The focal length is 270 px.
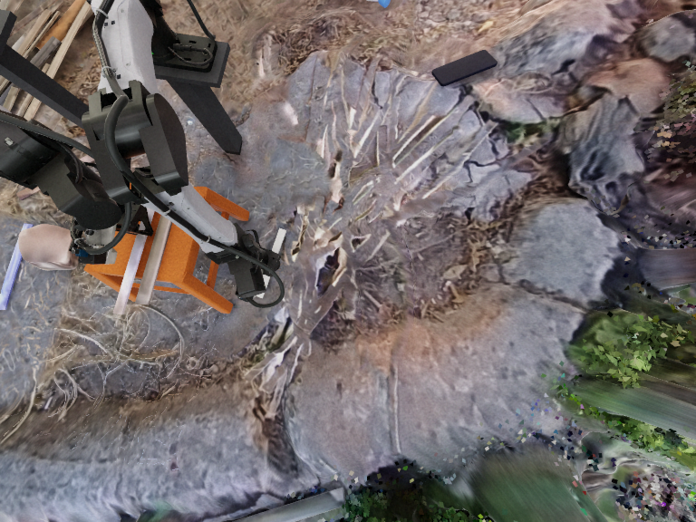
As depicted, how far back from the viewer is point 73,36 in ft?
2.878

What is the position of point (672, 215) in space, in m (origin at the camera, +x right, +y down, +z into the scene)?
(0.943, -0.133, 0.790)

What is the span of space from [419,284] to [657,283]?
2.192 ft

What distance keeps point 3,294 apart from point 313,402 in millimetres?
971

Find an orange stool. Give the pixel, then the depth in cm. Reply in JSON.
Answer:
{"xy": [179, 261], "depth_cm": 61.3}

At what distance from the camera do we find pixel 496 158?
799 mm

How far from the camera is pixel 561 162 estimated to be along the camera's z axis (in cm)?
75.0

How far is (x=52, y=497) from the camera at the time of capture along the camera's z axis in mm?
677

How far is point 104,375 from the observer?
31.00 inches

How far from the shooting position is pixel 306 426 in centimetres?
71.6

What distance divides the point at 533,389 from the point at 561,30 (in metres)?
0.936

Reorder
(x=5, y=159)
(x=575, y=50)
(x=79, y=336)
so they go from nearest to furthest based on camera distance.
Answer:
(x=5, y=159) < (x=575, y=50) < (x=79, y=336)

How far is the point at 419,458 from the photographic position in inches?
27.38

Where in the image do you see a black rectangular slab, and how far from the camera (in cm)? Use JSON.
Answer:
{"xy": [456, 67], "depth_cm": 80.3}

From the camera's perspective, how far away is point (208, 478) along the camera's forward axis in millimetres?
693

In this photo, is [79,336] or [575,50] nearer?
[575,50]

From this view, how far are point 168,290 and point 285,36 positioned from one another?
2.861ft

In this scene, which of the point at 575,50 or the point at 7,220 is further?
the point at 7,220

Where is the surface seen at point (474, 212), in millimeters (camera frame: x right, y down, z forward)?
(387, -149, 833)
